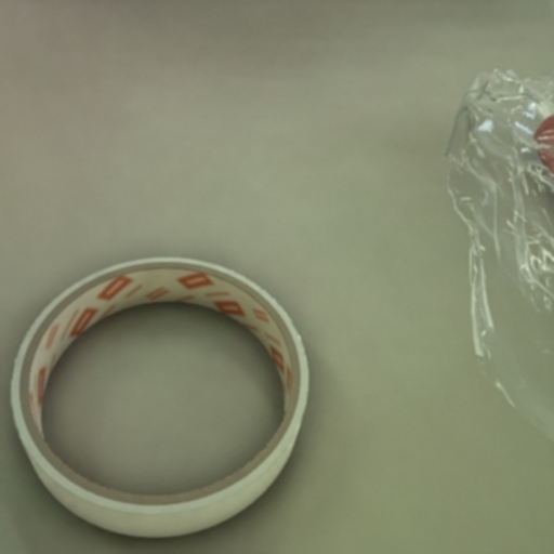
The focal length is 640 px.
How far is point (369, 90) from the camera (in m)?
0.315
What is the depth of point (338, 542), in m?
0.178
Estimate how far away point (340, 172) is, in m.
0.274
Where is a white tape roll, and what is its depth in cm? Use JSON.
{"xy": [133, 516], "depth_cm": 16.0}
